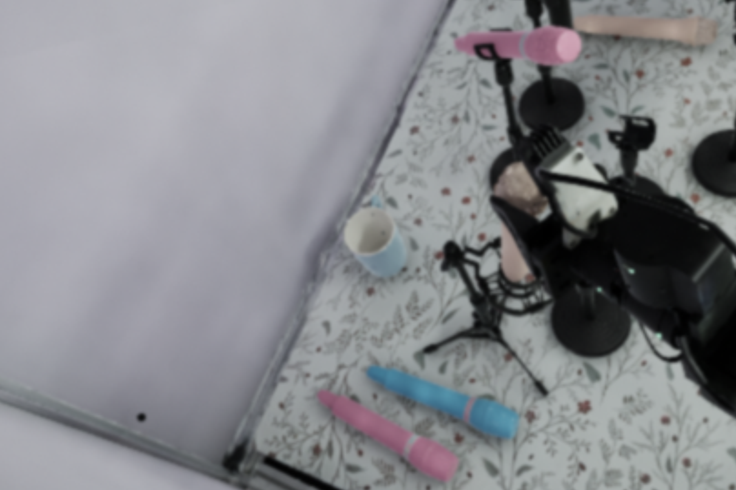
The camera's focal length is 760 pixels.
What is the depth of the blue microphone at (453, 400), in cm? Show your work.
Real span ≈ 22.9 cm
Endpoints: (376, 366), (517, 429)
Span in the image = √((517 − 376)² + (429 − 366)²) = 154 px
Distance = focal length × real span / span in the image = 760 × 22.9 / 154 = 113.0 cm
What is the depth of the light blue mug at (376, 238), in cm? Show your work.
Real span ≈ 12.1 cm
Endpoints: (354, 213), (402, 268)
Span in the image = √((402 − 354)² + (268 − 213)²) = 73 px
Distance = focal length × real span / span in the image = 760 × 12.1 / 73 = 126.0 cm
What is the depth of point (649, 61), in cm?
129.5
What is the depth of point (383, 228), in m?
1.235
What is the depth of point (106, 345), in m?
0.900
